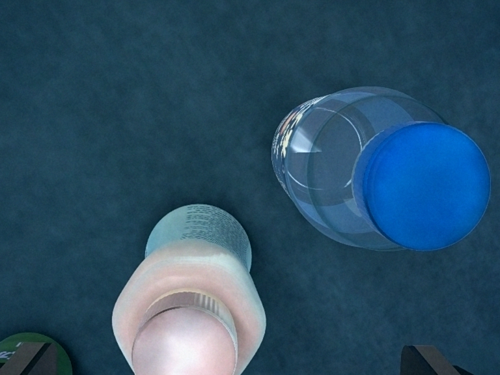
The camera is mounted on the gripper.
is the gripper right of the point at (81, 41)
yep
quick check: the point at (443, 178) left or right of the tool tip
I'd say right.
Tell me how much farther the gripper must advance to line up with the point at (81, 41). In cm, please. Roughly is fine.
The point at (81, 41) is 23cm ahead.
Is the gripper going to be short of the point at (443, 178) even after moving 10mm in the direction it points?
yep
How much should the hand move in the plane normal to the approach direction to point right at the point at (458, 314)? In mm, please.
Move the gripper 158mm to the right and 69mm down.
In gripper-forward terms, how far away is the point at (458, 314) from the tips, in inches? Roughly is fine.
Approximately 9in.
